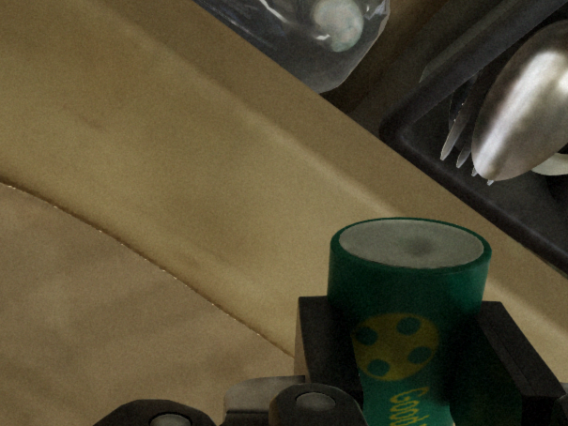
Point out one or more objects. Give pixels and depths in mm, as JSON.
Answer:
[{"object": "spoon", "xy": [545, 69], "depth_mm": 429}]

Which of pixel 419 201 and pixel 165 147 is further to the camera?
pixel 419 201

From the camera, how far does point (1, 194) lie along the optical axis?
0.256 m

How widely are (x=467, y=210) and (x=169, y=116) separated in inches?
3.74

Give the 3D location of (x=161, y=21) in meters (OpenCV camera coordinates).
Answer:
(-0.028, -0.044, 0.229)

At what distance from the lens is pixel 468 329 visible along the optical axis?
162mm

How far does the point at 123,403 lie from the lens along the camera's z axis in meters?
0.328

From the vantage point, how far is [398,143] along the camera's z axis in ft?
1.410

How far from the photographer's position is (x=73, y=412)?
1.098 ft

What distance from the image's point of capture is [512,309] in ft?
0.925

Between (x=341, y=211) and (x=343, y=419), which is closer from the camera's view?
(x=343, y=419)

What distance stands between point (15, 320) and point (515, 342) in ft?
0.611

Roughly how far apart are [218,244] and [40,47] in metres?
0.074

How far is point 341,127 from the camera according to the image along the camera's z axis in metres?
0.261

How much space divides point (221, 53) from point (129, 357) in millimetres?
113

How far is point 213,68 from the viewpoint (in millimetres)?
235

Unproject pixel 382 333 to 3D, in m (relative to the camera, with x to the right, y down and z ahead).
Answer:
(0.016, 0.019, 0.161)
